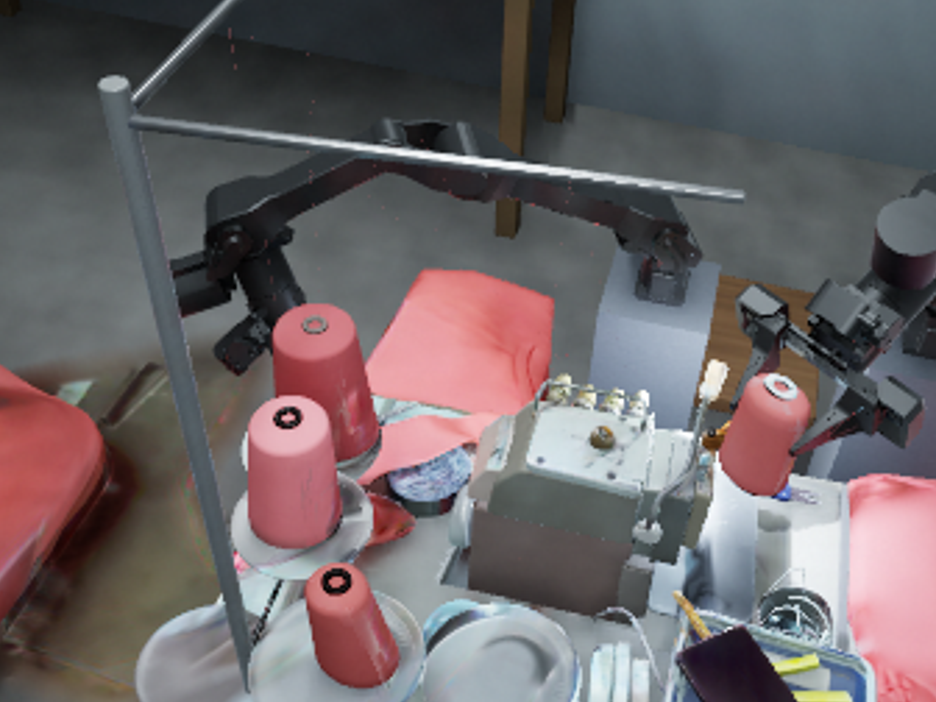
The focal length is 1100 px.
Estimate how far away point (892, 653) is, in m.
1.167
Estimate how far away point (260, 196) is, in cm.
114.2
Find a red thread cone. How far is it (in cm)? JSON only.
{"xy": [753, 466], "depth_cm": 93.6}
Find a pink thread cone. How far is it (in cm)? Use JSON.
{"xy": [338, 603], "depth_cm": 85.7}
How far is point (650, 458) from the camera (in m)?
1.087
